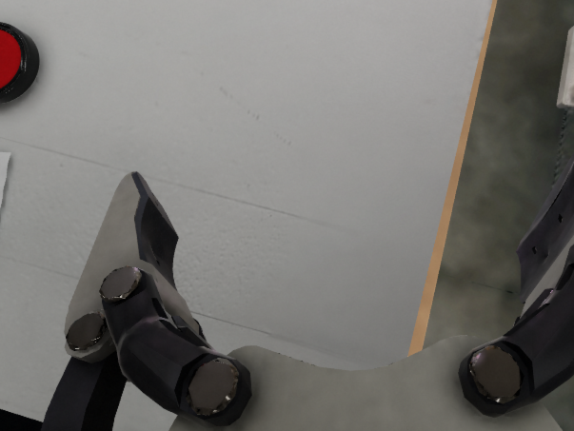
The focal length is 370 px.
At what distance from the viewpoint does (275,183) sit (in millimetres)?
302

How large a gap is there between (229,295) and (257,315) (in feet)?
0.09

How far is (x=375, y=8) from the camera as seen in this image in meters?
0.28

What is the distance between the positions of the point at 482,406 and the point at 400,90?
0.882 ft

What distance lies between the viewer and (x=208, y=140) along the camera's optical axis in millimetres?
314

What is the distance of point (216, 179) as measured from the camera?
1.024 ft

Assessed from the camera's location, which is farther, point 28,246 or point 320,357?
point 28,246

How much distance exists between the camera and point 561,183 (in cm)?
9.2

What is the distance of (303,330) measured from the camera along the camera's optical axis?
297mm

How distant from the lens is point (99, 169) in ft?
1.09

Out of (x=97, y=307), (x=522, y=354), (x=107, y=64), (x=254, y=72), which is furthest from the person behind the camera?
(x=107, y=64)

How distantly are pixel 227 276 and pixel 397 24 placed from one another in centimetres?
24.9

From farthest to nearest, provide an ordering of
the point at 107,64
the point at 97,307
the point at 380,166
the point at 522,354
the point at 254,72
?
1. the point at 107,64
2. the point at 254,72
3. the point at 380,166
4. the point at 97,307
5. the point at 522,354

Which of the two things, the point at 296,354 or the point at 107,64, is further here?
the point at 107,64

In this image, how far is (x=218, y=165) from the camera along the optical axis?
12.28 inches

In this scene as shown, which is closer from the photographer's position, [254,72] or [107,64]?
[254,72]

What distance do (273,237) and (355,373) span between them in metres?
0.24

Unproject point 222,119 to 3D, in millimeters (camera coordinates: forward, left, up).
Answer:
(312, 51, 82)

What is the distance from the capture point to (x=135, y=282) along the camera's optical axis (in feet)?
0.28

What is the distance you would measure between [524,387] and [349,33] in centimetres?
29.7

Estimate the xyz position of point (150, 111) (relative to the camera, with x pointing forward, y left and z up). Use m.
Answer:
(0.325, 0.110, 0.090)

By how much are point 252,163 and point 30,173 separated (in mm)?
185

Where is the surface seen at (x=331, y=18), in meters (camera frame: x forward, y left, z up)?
(0.292, -0.038, 0.169)
